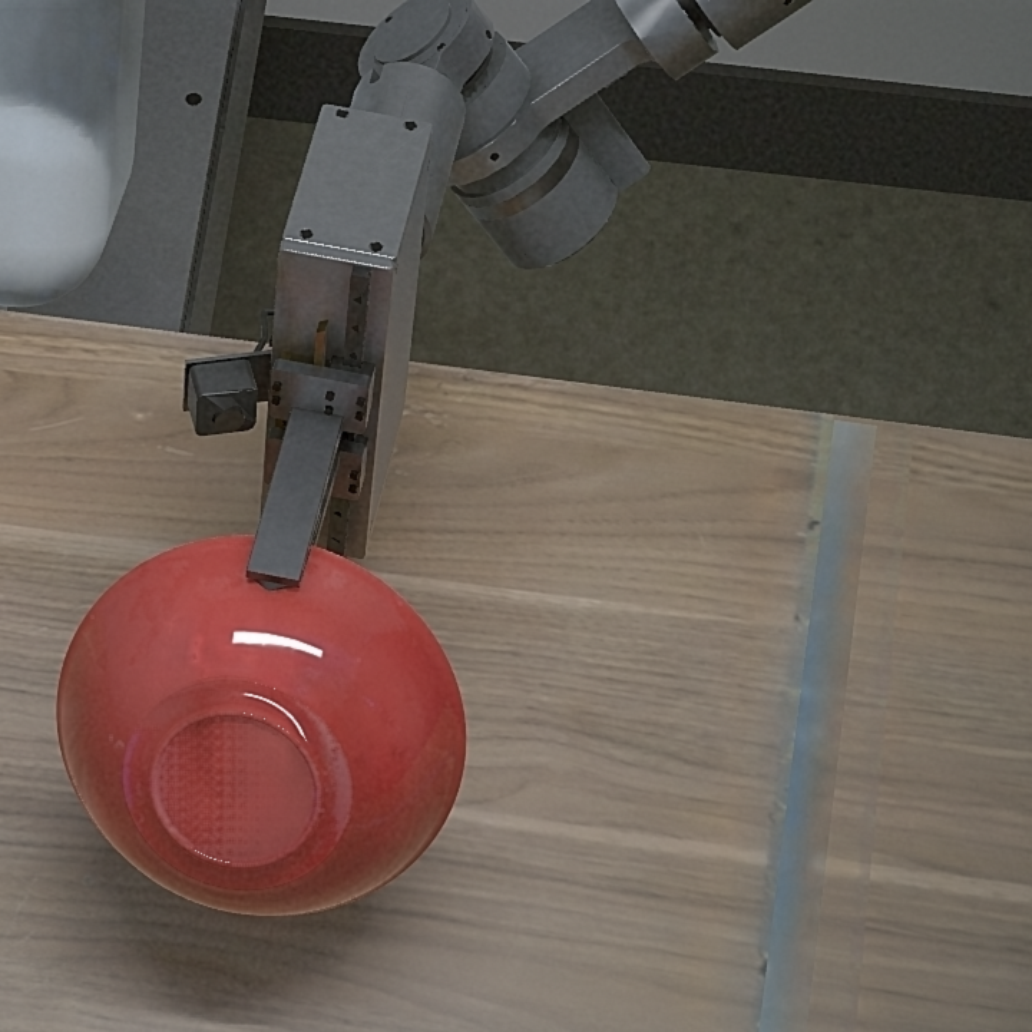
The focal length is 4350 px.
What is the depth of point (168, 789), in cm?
161.8
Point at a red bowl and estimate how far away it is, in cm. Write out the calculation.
Pixel: (242, 690)
Endpoints: (116, 580), (405, 869)
Size in the image = √((405 - 116)² + (869 - 580)²) = 409 px
Physical size ≈ 15.5 cm
Depth = focal length × physical size / size in the image = 4350 × 15.5 / 409 = 164.9 cm
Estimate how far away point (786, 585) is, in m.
1.797
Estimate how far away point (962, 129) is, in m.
2.946
